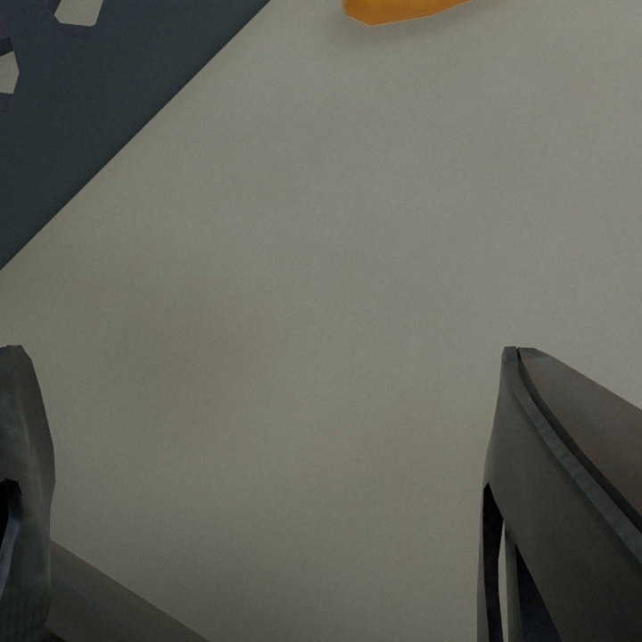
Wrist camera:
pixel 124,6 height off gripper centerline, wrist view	22 mm up.
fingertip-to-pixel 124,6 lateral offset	27 mm left.
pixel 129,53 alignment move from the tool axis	28 mm left, 15 mm up.
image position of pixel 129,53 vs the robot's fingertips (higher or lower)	Higher.
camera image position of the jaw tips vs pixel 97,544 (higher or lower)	Higher.
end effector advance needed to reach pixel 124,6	68 mm.
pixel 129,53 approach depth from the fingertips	71 mm.
